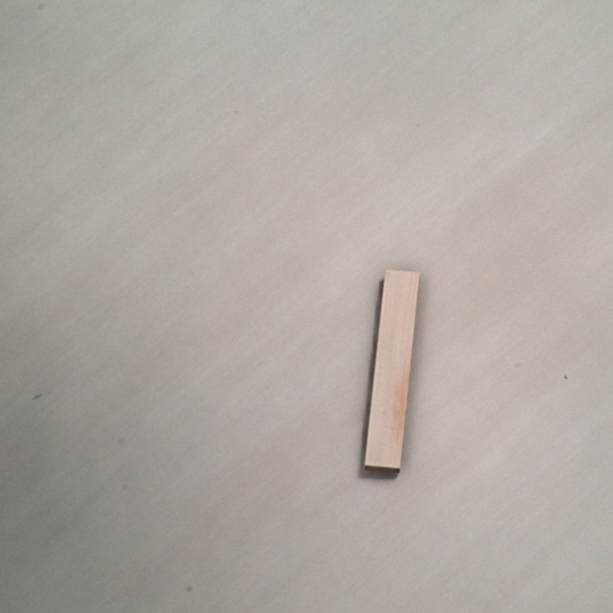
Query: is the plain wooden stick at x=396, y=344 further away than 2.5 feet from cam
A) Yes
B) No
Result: A)
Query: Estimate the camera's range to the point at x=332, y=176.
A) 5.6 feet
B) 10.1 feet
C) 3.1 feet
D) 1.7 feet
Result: A)
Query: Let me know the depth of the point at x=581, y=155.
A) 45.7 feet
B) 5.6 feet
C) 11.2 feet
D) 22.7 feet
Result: B)
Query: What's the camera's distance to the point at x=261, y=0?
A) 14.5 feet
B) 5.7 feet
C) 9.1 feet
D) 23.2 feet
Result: B)
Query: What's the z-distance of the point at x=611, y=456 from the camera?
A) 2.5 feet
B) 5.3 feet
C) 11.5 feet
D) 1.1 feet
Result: B)
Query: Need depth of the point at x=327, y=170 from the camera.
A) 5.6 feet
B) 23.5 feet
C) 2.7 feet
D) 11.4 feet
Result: A)
